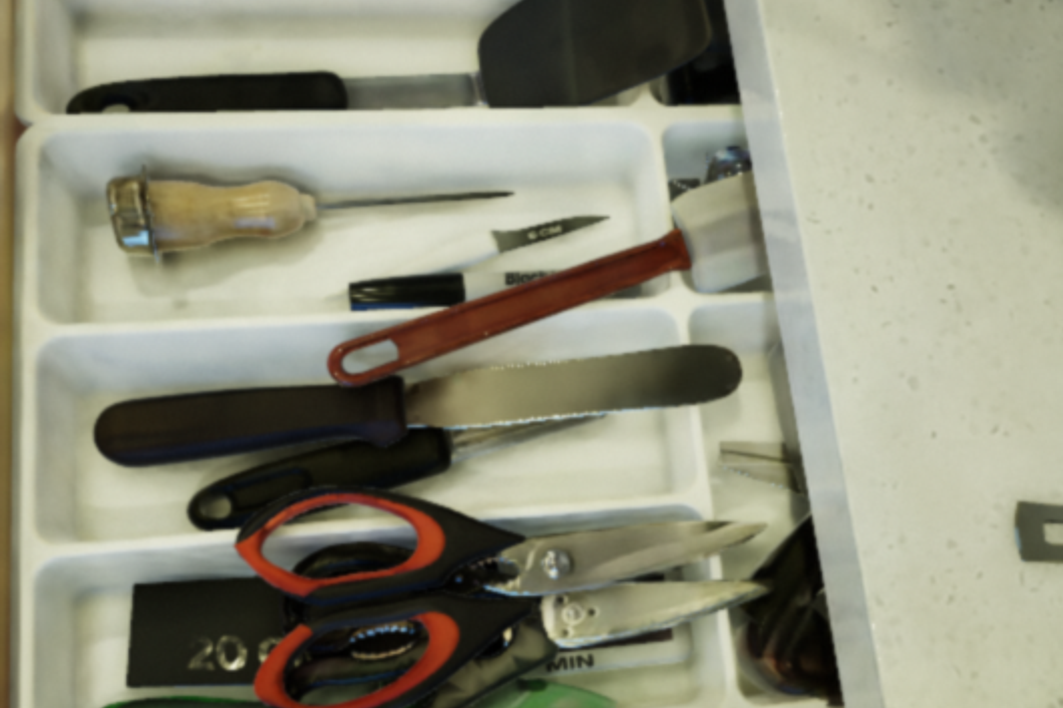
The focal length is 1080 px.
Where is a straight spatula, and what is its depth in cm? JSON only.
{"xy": [390, 414], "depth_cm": 46.4}
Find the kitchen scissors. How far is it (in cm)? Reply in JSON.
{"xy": [612, 550], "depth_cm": 45.1}
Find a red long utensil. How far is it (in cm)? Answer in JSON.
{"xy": [727, 245], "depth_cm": 49.7}
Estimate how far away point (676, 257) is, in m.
0.492
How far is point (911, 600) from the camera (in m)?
0.355
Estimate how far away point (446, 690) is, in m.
0.438
